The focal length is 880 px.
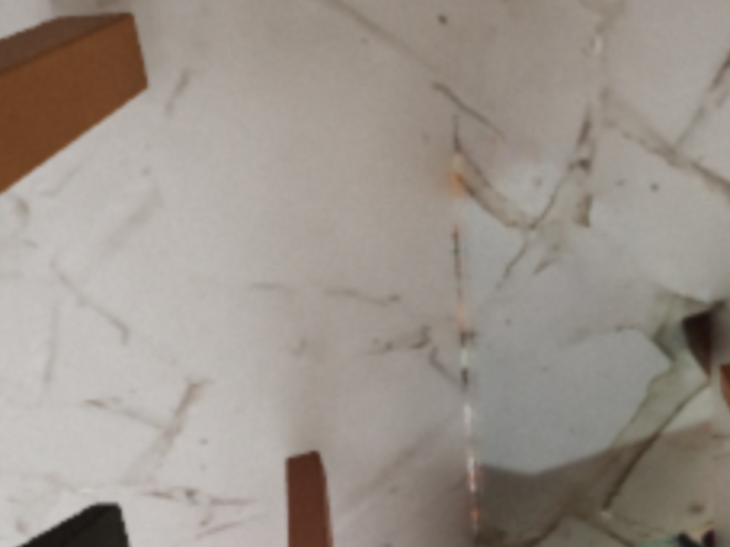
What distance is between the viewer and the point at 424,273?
0.922 meters

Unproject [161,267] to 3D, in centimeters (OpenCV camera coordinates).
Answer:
(-20.3, -0.7, 94.7)

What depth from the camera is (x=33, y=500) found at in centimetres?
109.0

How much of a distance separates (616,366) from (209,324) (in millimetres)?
441

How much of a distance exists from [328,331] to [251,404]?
12.9 cm

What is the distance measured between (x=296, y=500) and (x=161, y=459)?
0.611 ft

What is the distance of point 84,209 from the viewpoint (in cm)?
92.8

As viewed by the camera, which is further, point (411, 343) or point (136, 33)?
point (411, 343)

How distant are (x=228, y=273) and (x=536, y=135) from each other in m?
0.346

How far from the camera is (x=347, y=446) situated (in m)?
1.023

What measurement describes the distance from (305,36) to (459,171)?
0.631ft

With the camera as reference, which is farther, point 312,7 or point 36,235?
point 36,235

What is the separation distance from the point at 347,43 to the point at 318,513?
470 mm

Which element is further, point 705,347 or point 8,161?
point 705,347

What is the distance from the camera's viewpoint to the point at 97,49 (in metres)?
0.755

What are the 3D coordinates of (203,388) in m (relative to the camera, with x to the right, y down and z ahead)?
(-0.172, 0.126, 1.006)

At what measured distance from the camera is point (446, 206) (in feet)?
2.915

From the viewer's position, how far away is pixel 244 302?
956mm

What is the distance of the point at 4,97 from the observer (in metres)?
0.609

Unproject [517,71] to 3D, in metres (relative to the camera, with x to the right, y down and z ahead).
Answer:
(0.145, -0.192, 0.825)

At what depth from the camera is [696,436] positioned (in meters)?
0.977

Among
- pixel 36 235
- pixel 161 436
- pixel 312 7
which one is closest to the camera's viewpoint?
pixel 312 7

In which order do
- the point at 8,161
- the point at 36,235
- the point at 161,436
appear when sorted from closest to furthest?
the point at 8,161 → the point at 36,235 → the point at 161,436
